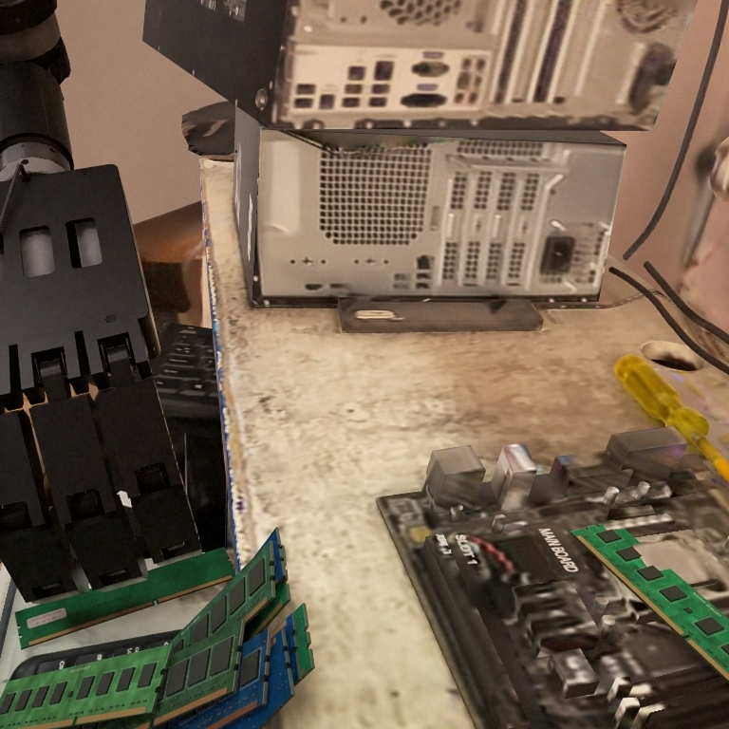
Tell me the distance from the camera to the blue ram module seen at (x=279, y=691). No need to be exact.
Looks like 28 centimetres.
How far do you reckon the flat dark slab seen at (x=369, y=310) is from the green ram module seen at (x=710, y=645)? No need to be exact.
About 36 centimetres.
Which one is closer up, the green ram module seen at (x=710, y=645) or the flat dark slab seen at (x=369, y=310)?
The closer one is the green ram module.
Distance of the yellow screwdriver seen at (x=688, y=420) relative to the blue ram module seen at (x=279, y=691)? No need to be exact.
Close to 33 centimetres.
